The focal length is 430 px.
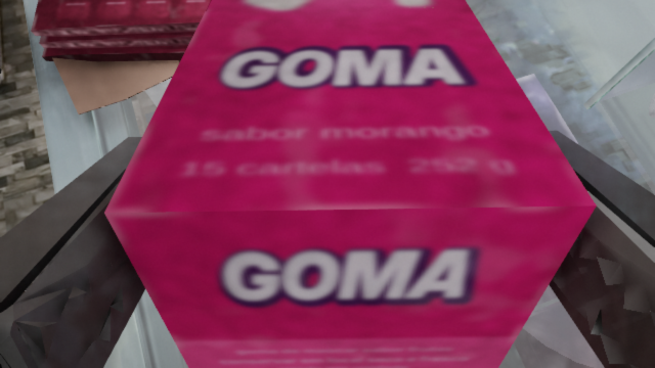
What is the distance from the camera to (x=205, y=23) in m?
0.08

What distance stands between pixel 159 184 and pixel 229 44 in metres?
0.04

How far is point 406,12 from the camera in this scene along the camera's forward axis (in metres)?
0.09

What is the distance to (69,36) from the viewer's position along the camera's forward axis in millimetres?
216

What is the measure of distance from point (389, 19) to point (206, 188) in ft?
0.18

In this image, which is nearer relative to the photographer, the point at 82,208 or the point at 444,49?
the point at 82,208

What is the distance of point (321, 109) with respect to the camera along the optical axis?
0.201ft

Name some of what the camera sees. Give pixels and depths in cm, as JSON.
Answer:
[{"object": "pink box", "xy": [451, 203], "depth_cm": 4.8}, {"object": "flat tan rectangle", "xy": [106, 85], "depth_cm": 22.4}]

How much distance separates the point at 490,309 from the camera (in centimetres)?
6.2

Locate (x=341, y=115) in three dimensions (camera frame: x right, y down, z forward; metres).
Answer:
(0.002, -0.010, 0.060)

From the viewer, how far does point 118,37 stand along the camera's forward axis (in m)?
0.22

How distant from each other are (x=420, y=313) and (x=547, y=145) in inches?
1.14

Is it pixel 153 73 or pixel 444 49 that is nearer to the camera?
pixel 444 49

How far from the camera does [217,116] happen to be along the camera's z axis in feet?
0.20

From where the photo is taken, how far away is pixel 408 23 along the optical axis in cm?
8.2

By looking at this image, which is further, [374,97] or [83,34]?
[83,34]

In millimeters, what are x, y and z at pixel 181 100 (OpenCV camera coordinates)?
(-22, -12, 64)
